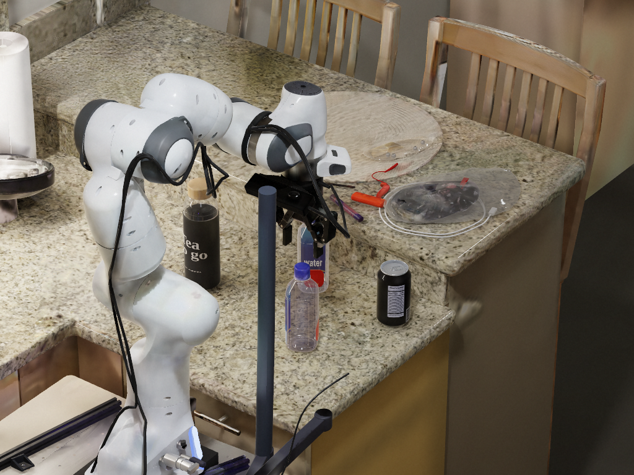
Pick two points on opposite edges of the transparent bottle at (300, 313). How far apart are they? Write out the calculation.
Physical size ≈ 6.3 cm
Edges: (285, 313), (318, 313)
Size in pixels = 318 − 285 = 33 px
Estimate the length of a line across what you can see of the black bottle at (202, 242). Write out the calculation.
Physical size ≈ 7.2 cm
Edges: (183, 243), (219, 242)
Size in pixels = √((219 − 183)² + (243 − 242)²) = 36 px
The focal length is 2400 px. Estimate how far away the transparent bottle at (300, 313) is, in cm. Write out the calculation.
Depth = focal length × physical size ÷ size in pixels = 2400 × 6.3 ÷ 33 = 458.2 cm
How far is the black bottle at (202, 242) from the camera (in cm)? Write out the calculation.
Depth = focal length × physical size ÷ size in pixels = 2400 × 7.2 ÷ 36 = 480.0 cm
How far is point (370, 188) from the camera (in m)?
4.881
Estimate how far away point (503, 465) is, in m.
5.182
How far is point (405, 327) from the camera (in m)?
4.664
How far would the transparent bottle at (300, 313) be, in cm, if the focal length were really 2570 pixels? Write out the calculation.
Depth = focal length × physical size ÷ size in pixels = 2570 × 6.3 ÷ 33 = 490.6 cm
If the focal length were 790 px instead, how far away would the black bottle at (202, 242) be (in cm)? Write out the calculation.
Depth = focal length × physical size ÷ size in pixels = 790 × 7.2 ÷ 36 = 158.0 cm
